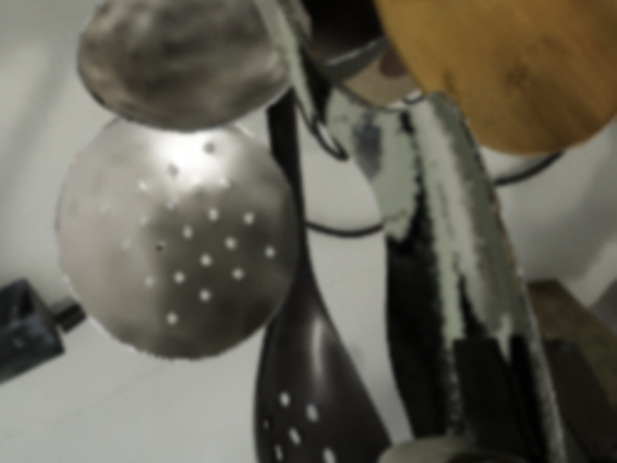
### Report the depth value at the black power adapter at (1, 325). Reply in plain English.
Estimated at 647 millimetres.

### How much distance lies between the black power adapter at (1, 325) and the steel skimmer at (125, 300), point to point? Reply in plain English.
The distance is about 321 millimetres.

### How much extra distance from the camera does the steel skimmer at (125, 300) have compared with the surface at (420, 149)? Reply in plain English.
Estimated 165 millimetres.

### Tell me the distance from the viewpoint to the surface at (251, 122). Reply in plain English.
646 millimetres from the camera.

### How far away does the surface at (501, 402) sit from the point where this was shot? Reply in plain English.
I'd estimate 145 millimetres.

